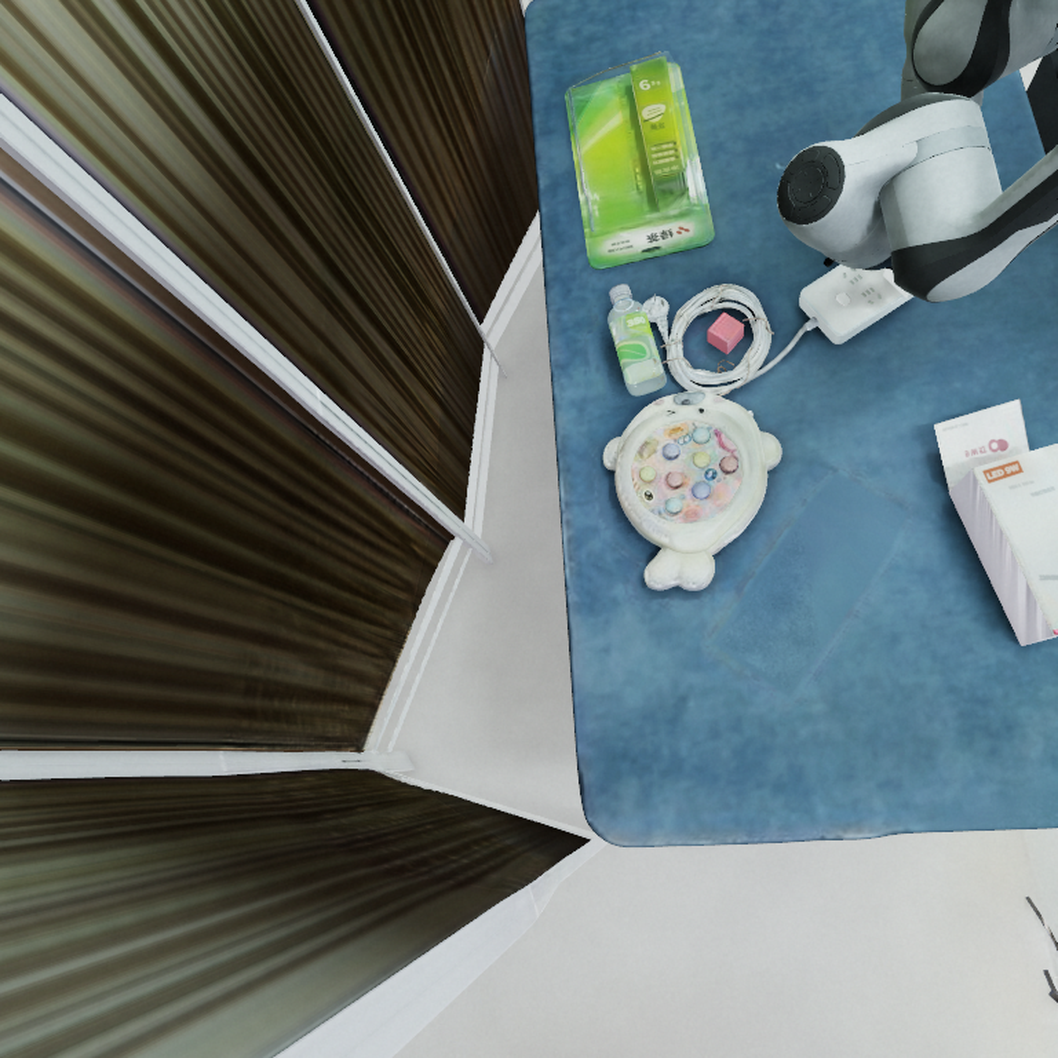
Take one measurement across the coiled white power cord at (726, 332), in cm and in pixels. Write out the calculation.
Physical size ≈ 14.4 cm
Endpoints: (666, 352), (767, 320)
Apparent size = √((767 − 666)² + (352 − 320)²) = 106 px
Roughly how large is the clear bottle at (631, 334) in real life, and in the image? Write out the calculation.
Physical size ≈ 15.4 cm
Endpoints: (619, 294), (649, 392)
Apparent size = √((649 − 619)² + (392 − 294)²) = 102 px
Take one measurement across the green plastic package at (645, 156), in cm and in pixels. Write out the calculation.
Physical size ≈ 19.3 cm
Endpoints: (576, 172), (696, 146)
Apparent size = √((696 − 576)² + (172 − 146)²) = 123 px
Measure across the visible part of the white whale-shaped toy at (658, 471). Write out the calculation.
Physical size ≈ 22.1 cm
Endpoints: (611, 440), (744, 528)
Apparent size = √((744 − 611)² + (528 − 440)²) = 159 px
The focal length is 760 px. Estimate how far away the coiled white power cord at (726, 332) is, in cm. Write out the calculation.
Depth = focal length × physical size ÷ apparent size = 760 × 14.4 ÷ 106 = 103.2 cm
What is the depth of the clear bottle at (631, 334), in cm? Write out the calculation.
Depth = focal length × physical size ÷ apparent size = 760 × 15.4 ÷ 102 = 114.7 cm
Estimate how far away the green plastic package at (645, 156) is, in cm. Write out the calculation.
Depth = focal length × physical size ÷ apparent size = 760 × 19.3 ÷ 123 = 119.3 cm
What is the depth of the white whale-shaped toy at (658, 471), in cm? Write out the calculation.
Depth = focal length × physical size ÷ apparent size = 760 × 22.1 ÷ 159 = 105.6 cm
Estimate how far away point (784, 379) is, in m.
1.06
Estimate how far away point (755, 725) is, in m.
0.95
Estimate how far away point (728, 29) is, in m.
1.25
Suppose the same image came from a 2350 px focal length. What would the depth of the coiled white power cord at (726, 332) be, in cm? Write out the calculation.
Depth = focal length × physical size ÷ apparent size = 2350 × 14.4 ÷ 106 = 319.2 cm
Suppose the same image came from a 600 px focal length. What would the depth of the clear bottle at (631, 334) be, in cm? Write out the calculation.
Depth = focal length × physical size ÷ apparent size = 600 × 15.4 ÷ 102 = 90.6 cm
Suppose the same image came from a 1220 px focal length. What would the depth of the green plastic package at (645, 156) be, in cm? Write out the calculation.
Depth = focal length × physical size ÷ apparent size = 1220 × 19.3 ÷ 123 = 191.4 cm
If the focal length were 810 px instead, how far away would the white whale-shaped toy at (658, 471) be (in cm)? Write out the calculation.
Depth = focal length × physical size ÷ apparent size = 810 × 22.1 ÷ 159 = 112.6 cm
